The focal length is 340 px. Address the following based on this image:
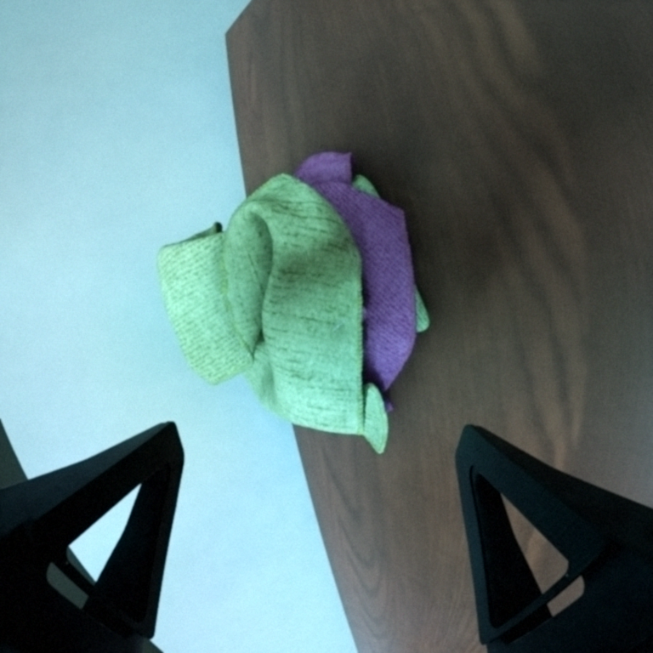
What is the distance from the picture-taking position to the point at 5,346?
224 mm

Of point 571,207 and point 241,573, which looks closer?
point 571,207

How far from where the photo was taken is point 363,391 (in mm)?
206

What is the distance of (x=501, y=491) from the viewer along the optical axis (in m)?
0.06

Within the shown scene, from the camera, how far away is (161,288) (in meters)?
0.22

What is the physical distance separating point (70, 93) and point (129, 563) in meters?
0.44

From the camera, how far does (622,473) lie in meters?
0.14

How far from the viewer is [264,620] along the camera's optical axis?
1.383 ft

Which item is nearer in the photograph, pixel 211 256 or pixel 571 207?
pixel 571 207

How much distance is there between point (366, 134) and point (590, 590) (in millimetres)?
280

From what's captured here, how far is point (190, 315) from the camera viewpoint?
0.21m

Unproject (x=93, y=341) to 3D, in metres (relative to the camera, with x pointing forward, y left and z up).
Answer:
(0.288, 0.240, -0.015)

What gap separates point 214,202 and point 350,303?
266 mm

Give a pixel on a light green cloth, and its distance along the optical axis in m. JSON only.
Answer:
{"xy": [281, 277], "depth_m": 0.164}

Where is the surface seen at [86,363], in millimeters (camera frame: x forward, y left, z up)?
(283, 248, -38)

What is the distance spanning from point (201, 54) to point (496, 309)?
471 millimetres

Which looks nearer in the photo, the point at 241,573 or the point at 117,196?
the point at 117,196

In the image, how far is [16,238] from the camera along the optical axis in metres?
0.23
